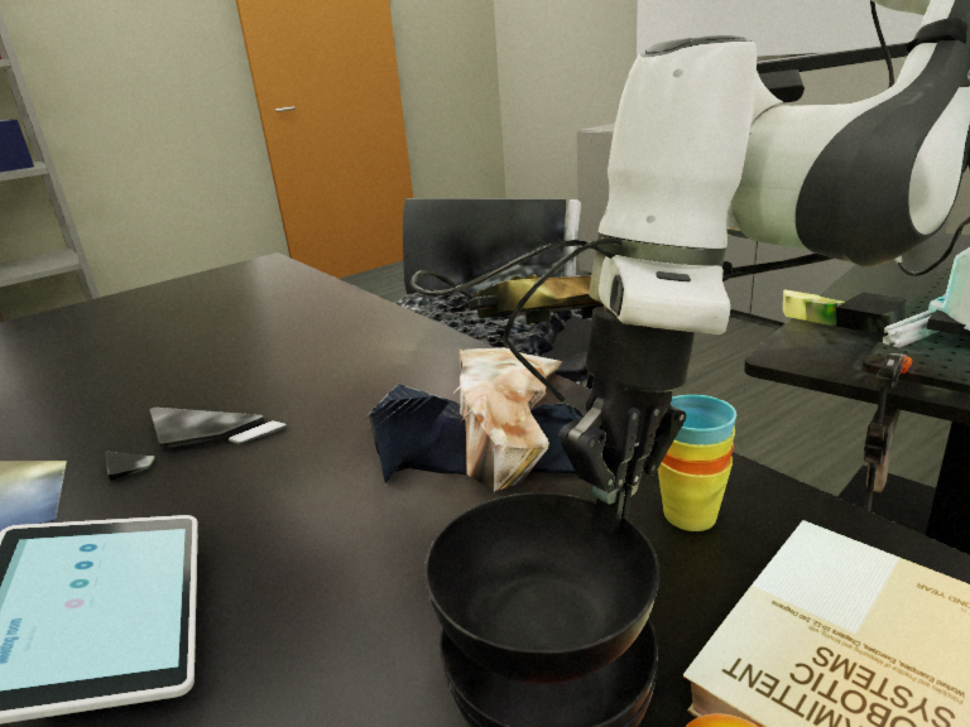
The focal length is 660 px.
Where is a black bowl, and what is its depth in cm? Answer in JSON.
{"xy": [579, 615], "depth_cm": 51.6}
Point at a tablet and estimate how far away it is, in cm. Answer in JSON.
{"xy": [71, 648], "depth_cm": 59.0}
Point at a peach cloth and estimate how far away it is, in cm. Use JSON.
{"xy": [495, 404], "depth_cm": 87.5}
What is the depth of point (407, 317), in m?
1.42
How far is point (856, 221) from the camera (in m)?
0.40
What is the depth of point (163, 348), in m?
1.38
